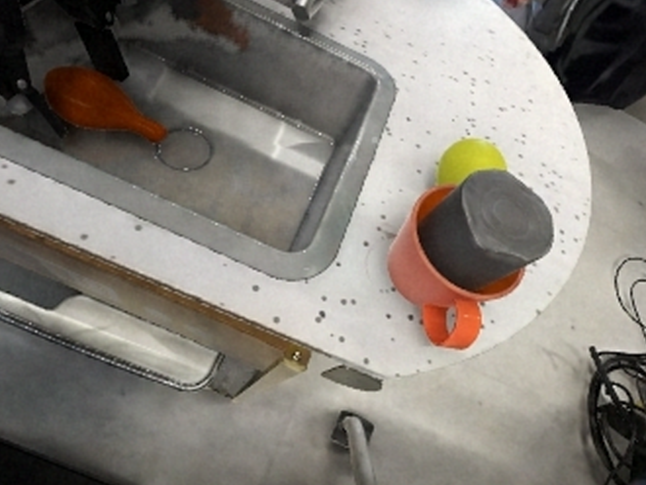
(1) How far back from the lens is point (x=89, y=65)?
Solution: 280 mm from the camera.
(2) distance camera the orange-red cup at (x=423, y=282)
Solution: The camera is 162 mm from the orange-red cup at (x=423, y=282).
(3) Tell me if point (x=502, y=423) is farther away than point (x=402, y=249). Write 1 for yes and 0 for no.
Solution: 1
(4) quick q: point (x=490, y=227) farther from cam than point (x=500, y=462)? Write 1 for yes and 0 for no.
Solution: 0
